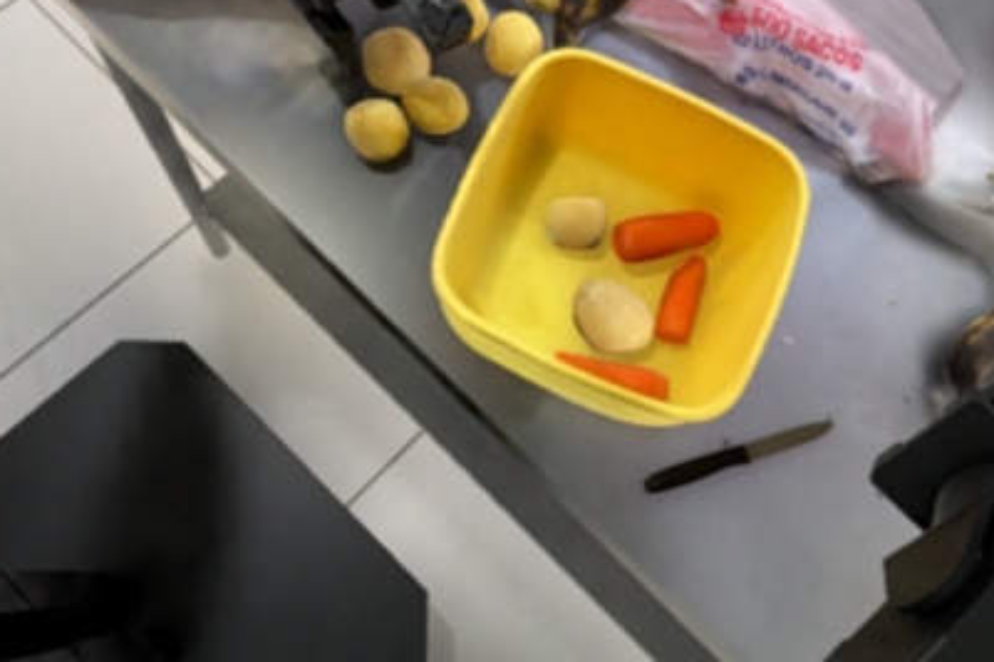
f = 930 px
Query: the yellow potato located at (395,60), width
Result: approximately 1.9 in
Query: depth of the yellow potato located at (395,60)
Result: approximately 25.7 in
